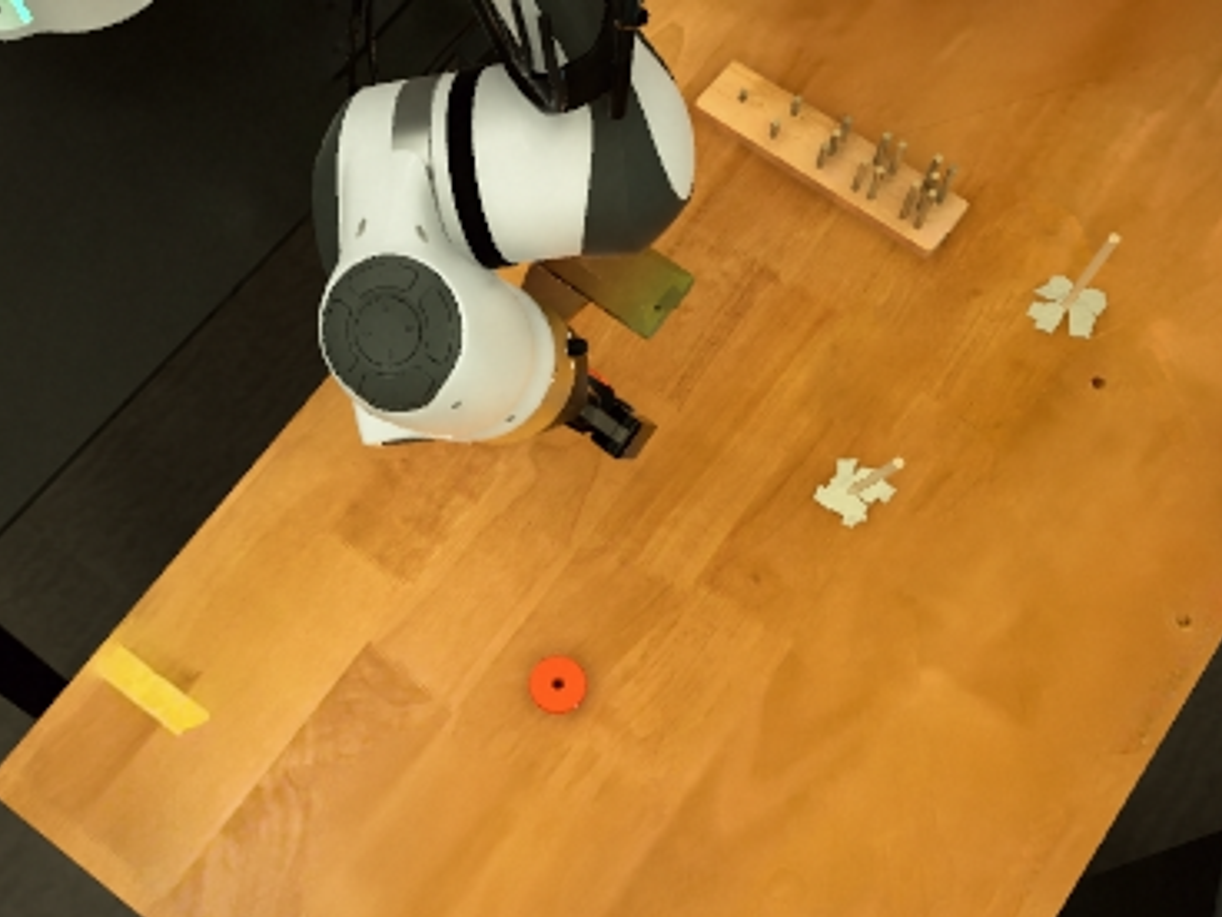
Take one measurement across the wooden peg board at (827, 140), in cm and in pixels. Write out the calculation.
Real span: about 21.1 cm
Edge pixels: (721, 74), (957, 222)
Apparent span = sqrt((957 - 721)^2 + (222 - 74)^2) = 279 px
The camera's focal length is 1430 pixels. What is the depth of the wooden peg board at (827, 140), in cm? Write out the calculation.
Distance = focal length * real span / apparent span = 1430 * 21.1 / 279 = 108.1 cm
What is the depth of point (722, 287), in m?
1.045
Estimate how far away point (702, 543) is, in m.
0.976
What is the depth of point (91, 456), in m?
1.784
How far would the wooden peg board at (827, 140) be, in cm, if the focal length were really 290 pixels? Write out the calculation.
Distance = focal length * real span / apparent span = 290 * 21.1 / 279 = 21.9 cm
